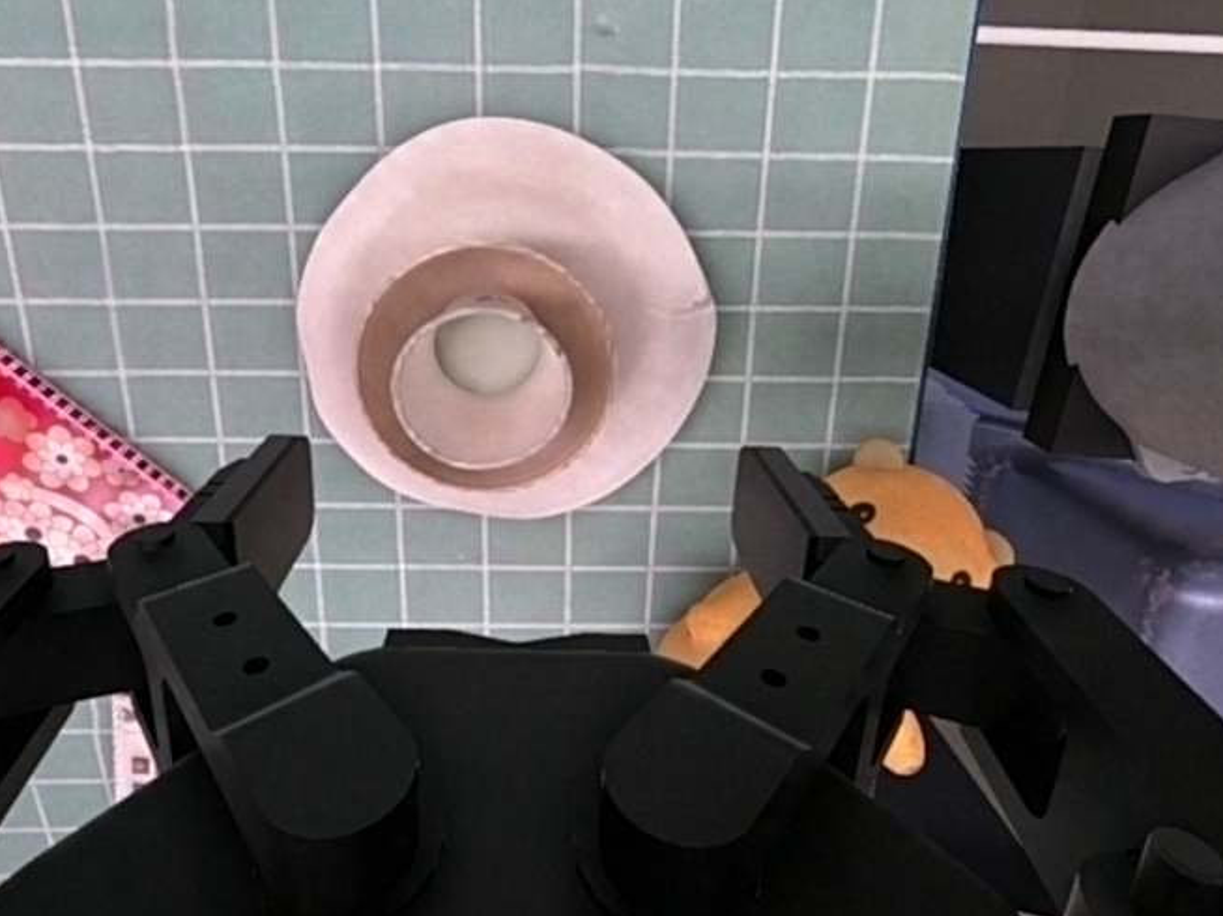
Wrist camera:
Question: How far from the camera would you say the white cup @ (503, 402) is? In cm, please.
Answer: 36.1 centimeters

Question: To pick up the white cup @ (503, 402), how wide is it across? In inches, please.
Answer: 2.9 inches

